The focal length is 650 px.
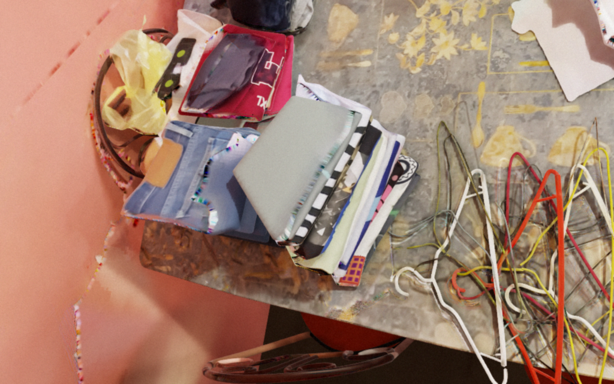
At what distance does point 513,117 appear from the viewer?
119.9 cm

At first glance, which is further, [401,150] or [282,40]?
[282,40]

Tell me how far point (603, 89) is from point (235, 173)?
661 millimetres

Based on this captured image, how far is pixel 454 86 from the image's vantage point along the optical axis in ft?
4.151

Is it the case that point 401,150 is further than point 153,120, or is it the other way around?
point 153,120

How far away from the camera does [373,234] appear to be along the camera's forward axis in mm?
1233

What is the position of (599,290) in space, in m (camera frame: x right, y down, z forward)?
(0.484, 0.163, 1.072)

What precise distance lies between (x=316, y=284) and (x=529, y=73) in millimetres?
576

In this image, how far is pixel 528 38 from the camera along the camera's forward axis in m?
1.219

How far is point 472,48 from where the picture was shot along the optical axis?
1.265 metres

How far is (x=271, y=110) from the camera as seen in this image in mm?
1379

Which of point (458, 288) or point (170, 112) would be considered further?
point (170, 112)

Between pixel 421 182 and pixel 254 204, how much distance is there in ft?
1.158

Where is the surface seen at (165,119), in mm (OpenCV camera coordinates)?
(-322, -164, 1469)

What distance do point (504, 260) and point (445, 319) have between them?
15.0 cm

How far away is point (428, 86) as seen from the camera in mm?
1290

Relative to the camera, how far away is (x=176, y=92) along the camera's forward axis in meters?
1.484
